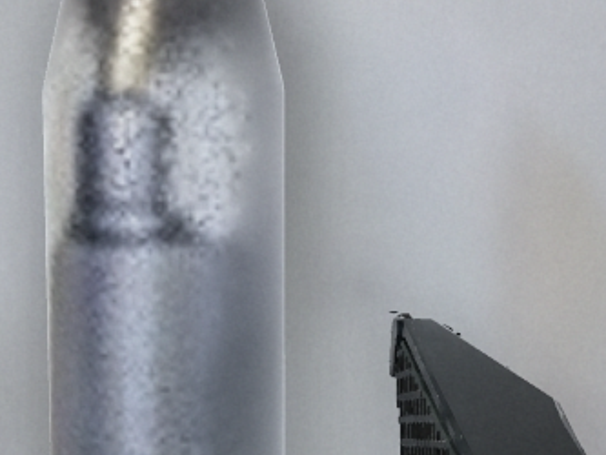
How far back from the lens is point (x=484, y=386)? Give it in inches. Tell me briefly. Point (x=484, y=386) has a depth from the camera of 3.8 inches.
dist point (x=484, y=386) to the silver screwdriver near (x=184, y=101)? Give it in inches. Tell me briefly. Going straight from point (x=484, y=386) to the silver screwdriver near (x=184, y=101) covers 1.2 inches.
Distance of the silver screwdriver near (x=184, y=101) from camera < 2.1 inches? no
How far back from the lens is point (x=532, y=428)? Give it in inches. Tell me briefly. The distance from the camera to point (x=532, y=428) is 3.6 inches.
